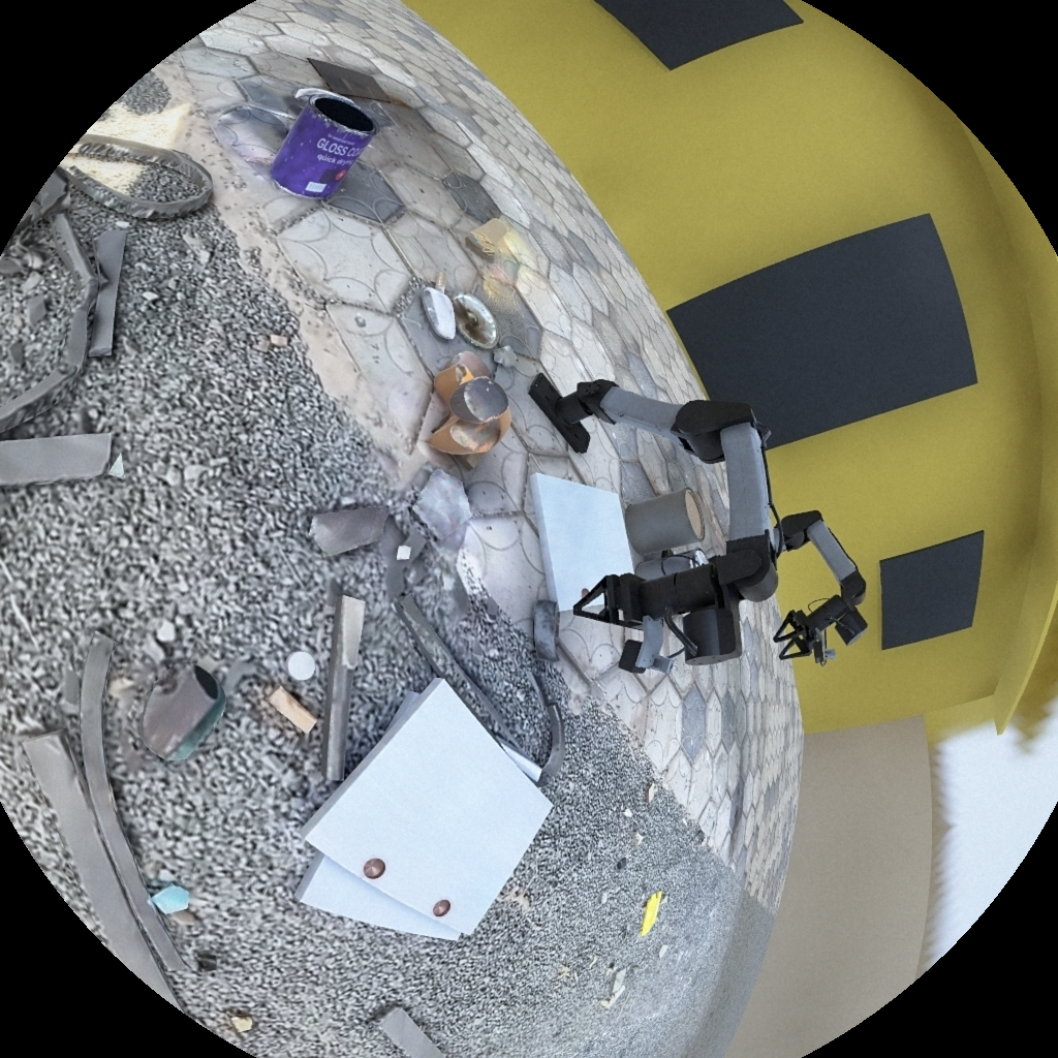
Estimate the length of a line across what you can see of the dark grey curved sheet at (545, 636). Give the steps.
Physical size ≈ 10.4 cm
Edges: (543, 599), (547, 661)
Size in pixels = √((547 - 543)² + (661 - 599)²) = 62 px
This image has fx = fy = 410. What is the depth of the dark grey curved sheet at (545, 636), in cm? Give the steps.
Depth = focal length · physical size / size in pixels = 410 · 10.4 / 62 = 68.8 cm
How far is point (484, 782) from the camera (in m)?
0.464
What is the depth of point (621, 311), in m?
1.653
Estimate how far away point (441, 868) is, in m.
0.376
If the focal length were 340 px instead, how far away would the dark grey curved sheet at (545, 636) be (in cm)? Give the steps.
Depth = focal length · physical size / size in pixels = 340 · 10.4 / 62 = 57.0 cm
